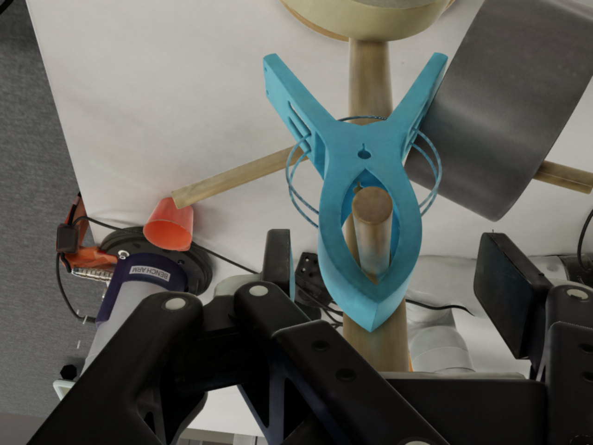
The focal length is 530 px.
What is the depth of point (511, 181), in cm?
21.5
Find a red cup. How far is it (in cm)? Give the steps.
Location: (159, 228)
Endpoints: (150, 216), (192, 233)
Size in pixels = √((192 - 150)² + (233 - 216)²) = 45 px
Physical size ≈ 5.2 cm
Depth = focal length × physical size / size in pixels = 530 × 5.2 / 45 = 61.2 cm
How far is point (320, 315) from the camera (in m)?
0.77
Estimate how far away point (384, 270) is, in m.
0.16
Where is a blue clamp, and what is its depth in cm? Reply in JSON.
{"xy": [347, 159], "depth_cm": 18.8}
